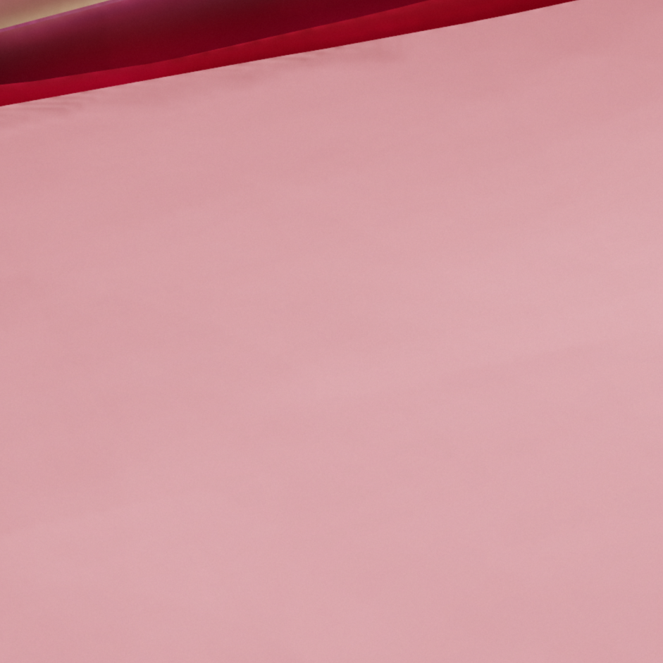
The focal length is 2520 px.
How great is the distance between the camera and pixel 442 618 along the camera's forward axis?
0.44 metres

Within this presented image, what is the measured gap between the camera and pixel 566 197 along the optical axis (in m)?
0.52

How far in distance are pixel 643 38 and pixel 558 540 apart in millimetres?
140

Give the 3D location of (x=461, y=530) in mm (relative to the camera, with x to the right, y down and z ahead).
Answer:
(24, 36, 457)

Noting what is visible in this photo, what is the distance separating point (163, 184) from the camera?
518 mm

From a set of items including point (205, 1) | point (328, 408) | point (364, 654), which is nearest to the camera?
point (364, 654)

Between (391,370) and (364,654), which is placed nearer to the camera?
(364,654)

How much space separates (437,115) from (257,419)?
0.09m

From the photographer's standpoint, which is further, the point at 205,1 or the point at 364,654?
the point at 205,1

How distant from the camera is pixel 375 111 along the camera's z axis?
533 mm

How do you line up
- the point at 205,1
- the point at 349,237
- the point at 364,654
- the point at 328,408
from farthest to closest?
the point at 205,1 > the point at 349,237 > the point at 328,408 > the point at 364,654

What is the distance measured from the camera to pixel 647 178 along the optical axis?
1.702 feet

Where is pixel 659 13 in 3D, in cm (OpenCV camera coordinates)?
(7.2, -7.0, 55.3)

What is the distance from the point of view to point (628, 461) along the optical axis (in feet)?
1.54

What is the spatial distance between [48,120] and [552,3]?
12.0 cm

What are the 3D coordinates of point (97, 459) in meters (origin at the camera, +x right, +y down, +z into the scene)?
(-0.043, 0.024, 0.468)

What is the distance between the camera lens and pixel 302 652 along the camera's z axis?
43.9 centimetres

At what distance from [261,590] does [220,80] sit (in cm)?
13.6

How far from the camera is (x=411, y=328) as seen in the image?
491 millimetres

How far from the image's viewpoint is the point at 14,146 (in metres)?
0.53

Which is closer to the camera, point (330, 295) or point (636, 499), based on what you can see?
point (636, 499)

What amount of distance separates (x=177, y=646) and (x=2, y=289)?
94 mm
